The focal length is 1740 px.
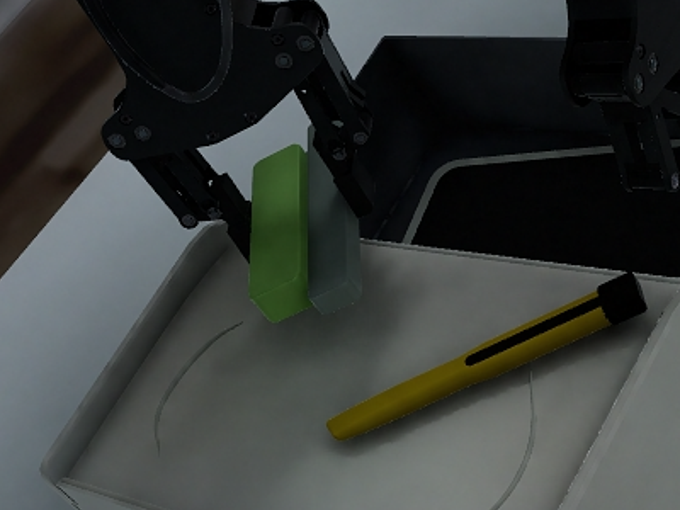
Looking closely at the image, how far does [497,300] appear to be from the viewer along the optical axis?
607 millimetres

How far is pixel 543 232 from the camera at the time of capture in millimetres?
699

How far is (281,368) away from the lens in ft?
2.10

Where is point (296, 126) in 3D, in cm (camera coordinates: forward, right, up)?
(87.5, -2.2, 6.5)

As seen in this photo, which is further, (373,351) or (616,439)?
(373,351)

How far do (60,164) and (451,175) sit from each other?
1.83m

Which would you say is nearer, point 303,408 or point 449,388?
point 449,388

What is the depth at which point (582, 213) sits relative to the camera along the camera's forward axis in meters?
0.69

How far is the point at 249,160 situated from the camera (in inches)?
34.58

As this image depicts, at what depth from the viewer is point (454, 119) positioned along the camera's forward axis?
2.608 feet

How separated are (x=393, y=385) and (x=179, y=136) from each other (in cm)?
11.8

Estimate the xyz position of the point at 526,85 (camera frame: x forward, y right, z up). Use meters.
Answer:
(0.741, 0.079, 0.072)

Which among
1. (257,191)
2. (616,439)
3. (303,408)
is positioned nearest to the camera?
(616,439)

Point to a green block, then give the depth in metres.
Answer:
[308, 274], 0.620 metres

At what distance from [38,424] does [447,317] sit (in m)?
0.29

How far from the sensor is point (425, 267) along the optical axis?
2.107 ft

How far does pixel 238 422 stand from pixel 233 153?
28.0 cm

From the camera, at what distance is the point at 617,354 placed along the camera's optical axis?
0.56 meters
